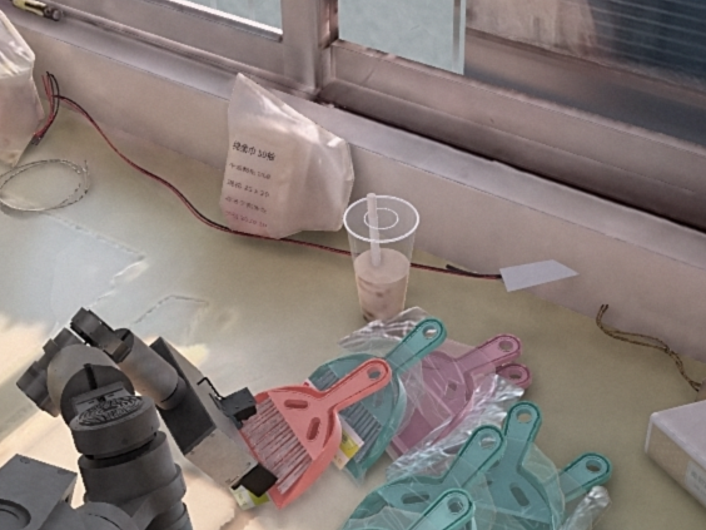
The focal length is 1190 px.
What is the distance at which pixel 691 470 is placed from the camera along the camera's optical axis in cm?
129.2

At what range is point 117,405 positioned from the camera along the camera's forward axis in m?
0.897

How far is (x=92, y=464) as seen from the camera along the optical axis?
880 millimetres

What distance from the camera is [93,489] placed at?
0.876 meters

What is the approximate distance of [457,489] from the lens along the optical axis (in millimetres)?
1230

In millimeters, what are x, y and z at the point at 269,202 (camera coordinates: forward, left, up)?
(1618, 113, 85)

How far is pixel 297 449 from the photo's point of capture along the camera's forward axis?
1343 millimetres

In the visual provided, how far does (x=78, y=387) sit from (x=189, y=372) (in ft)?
1.029

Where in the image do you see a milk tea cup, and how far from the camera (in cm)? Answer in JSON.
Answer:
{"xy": [396, 223], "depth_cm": 143.3}

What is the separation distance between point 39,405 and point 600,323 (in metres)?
0.708

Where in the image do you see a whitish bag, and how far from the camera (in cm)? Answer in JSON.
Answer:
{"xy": [298, 173], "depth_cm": 160.4}

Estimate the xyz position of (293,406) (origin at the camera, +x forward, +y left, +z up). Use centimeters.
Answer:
(138.4, 6.9, -16.2)

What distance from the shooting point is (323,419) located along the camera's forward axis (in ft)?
4.378

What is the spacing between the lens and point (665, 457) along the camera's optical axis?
1.325 meters

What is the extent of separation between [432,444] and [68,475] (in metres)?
0.748
